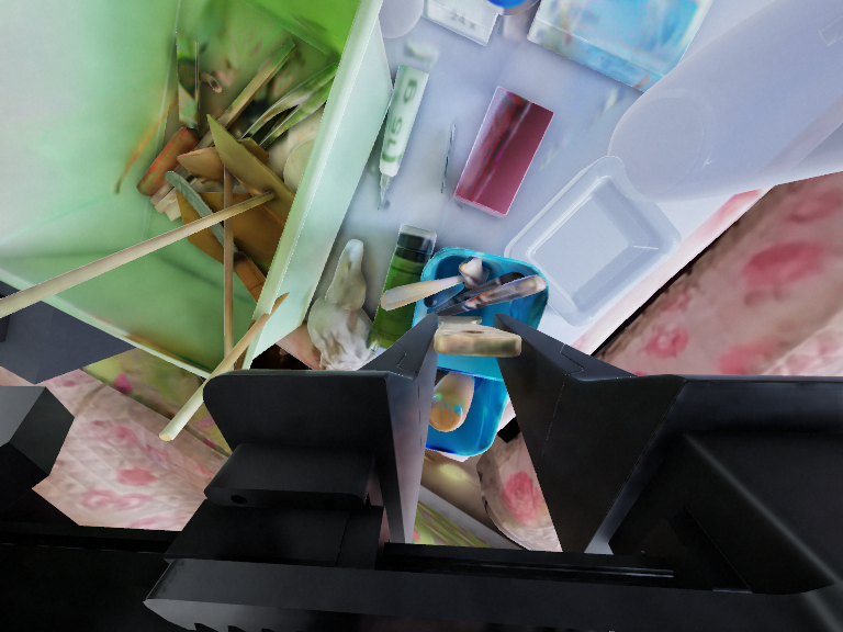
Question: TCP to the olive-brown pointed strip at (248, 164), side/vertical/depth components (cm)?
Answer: 18.9 centimeters to the left, 7.3 centimeters up, 16.8 centimeters forward

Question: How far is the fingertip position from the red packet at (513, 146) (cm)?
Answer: 20.6 centimeters

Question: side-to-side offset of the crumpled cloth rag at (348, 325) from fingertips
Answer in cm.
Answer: 10.6 centimeters to the left

